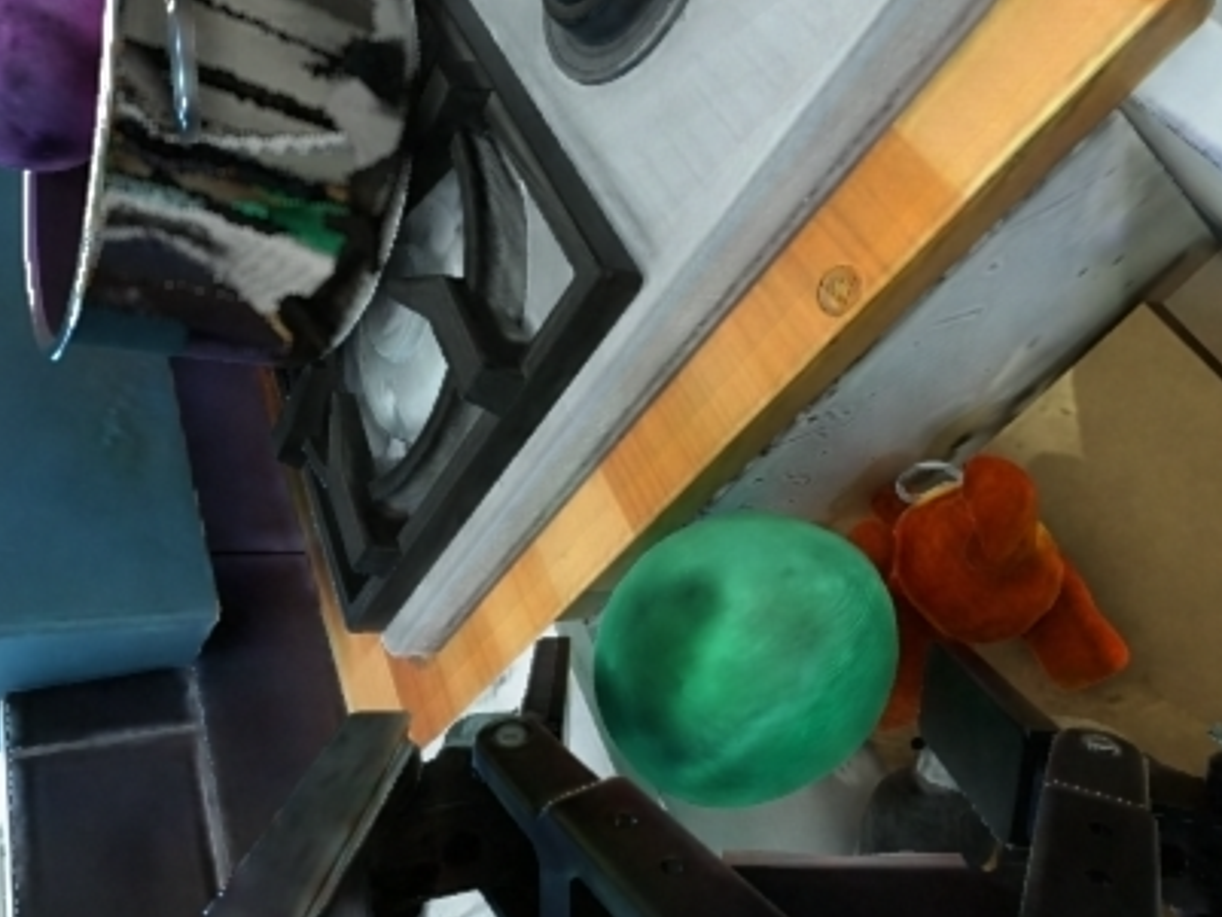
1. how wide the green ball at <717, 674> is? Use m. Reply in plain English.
About 0.060 m.
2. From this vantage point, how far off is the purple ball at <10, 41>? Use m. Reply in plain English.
Roughly 0.170 m from the viewpoint.
